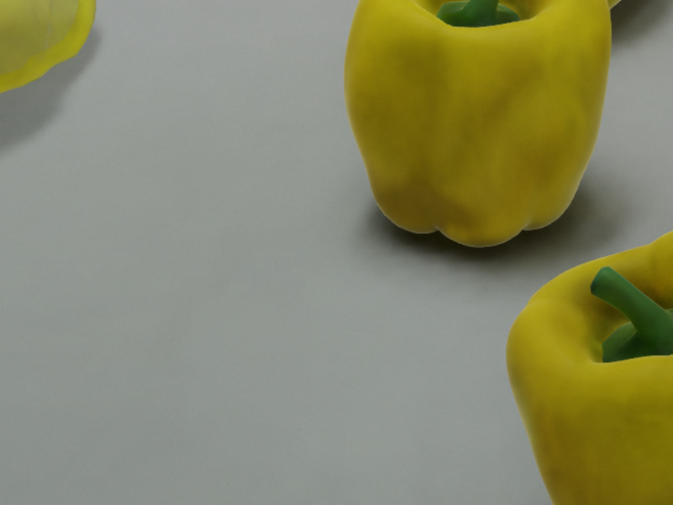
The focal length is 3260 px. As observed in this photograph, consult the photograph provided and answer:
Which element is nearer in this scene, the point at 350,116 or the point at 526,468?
the point at 526,468

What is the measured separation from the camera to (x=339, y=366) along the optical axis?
861mm

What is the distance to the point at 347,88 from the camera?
0.899 metres

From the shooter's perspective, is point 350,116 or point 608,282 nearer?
point 608,282

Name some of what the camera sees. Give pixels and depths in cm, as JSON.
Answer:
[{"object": "yellow pepper", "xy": [498, 31], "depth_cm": 87.3}]

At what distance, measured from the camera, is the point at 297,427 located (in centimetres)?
83.6

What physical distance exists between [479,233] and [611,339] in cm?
15.4

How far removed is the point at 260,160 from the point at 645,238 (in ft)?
0.398

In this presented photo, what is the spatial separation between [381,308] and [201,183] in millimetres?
90

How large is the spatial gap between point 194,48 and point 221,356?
0.610ft

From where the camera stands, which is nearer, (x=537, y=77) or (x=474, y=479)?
(x=474, y=479)

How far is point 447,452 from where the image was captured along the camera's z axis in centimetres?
82.4

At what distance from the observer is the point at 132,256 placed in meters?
0.915

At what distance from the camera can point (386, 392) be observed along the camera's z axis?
0.849 m

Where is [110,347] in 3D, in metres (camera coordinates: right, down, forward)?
(-0.060, 0.025, 0.873)

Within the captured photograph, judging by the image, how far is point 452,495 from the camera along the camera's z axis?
0.807m

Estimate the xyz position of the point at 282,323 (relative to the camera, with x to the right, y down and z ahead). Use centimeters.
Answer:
(-1.5, 1.9, 88.1)

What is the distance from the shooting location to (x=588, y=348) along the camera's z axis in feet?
2.439
